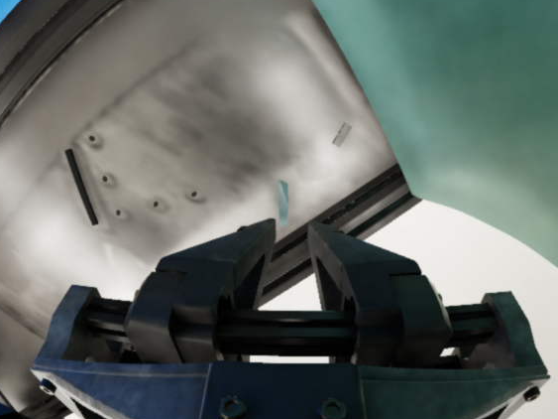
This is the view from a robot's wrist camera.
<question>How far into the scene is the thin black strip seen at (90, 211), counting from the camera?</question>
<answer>approximately 14.7 centimetres</answer>
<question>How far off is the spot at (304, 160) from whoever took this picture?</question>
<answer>approximately 16.8 centimetres</answer>
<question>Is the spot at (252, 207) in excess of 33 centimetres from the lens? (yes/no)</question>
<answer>no</answer>
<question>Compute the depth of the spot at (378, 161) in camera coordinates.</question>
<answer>approximately 17.9 centimetres</answer>
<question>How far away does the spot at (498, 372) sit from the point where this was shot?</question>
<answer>approximately 5.8 centimetres</answer>
